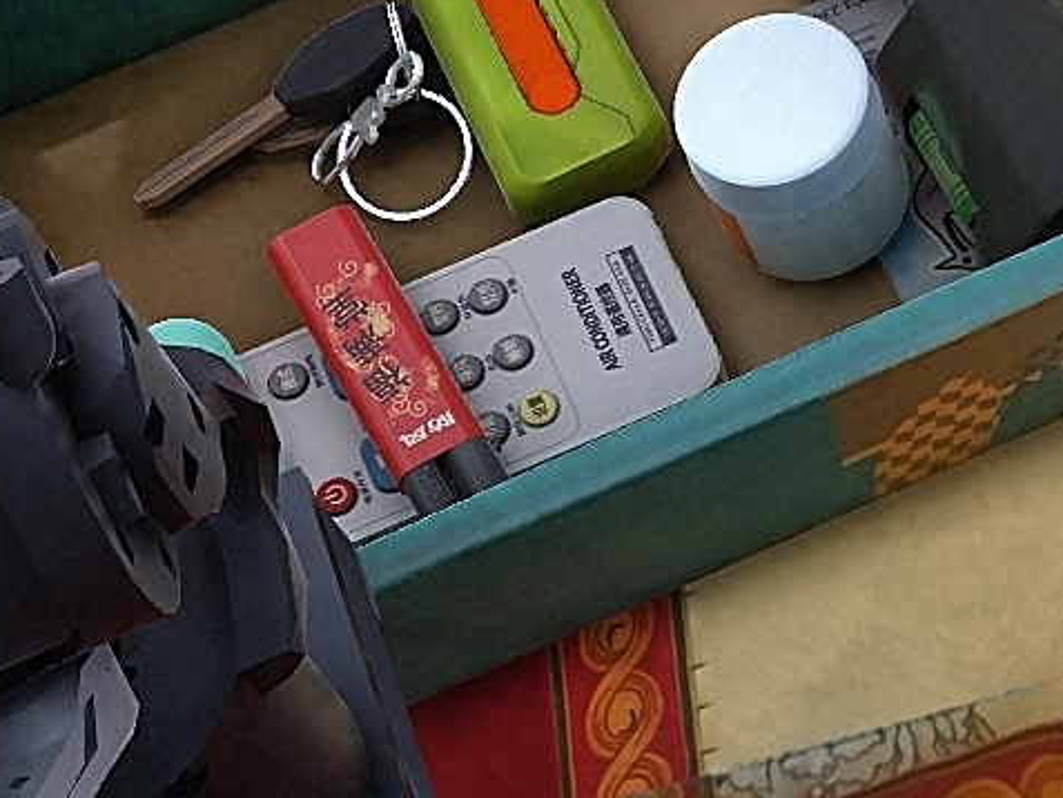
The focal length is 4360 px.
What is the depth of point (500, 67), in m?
0.944
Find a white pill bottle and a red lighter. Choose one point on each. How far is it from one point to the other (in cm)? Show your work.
White pill bottle: pixel (865, 228), depth ≈ 91.0 cm
Red lighter: pixel (422, 415), depth ≈ 89.0 cm
Gap across the image ≈ 9.9 cm
Depth gap = 91.0 - 89.0 = 2.0 cm
Distance = √(gap across the image² + depth gap²) = √(9.9² + 2.0²) = 10.1 cm
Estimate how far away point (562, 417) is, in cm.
89.7
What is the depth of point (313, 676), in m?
0.666
